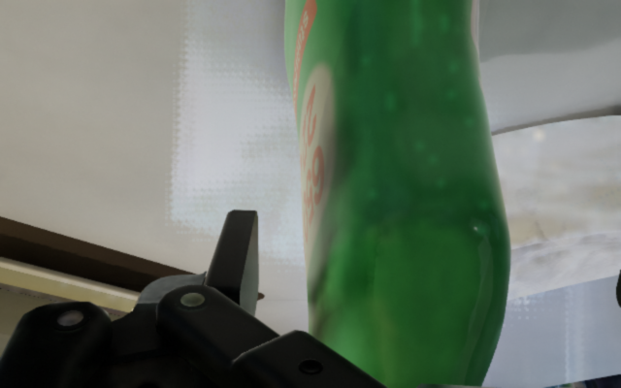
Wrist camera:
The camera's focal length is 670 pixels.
Q: how far in front of the tool tip is the spot at pixel x=95, y=156, along the approach
A: about 15.0 cm
Q: Give me the side offset to the spot at pixel x=299, y=199, measured from the fingertips.
A: 3.7 cm to the left
Q: Is the gripper going to be short of the spot at pixel x=299, y=199 even after moving 40 cm in the direction it points? (yes/no)
A: no
Q: Are my finger tips less than 30 cm off from the spot at pixel x=236, y=134? (yes/no)
A: yes
Q: how far is the spot at pixel x=95, y=156 off the gripper centerline, left or right?
A: 13.4 cm to the left
